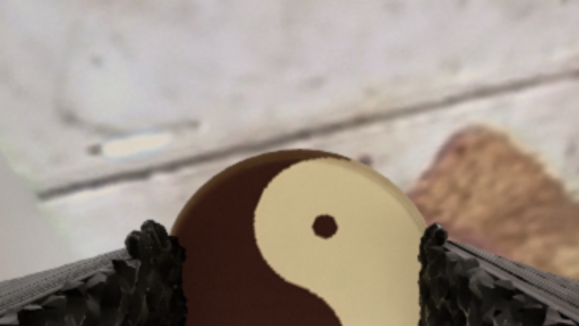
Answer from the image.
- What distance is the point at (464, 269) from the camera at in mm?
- 67 mm
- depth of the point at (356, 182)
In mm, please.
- 90 mm
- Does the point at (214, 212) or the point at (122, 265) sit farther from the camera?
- the point at (214, 212)
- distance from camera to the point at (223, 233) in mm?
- 93 mm
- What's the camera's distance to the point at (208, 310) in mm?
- 96 mm
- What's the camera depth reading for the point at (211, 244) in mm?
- 93 mm
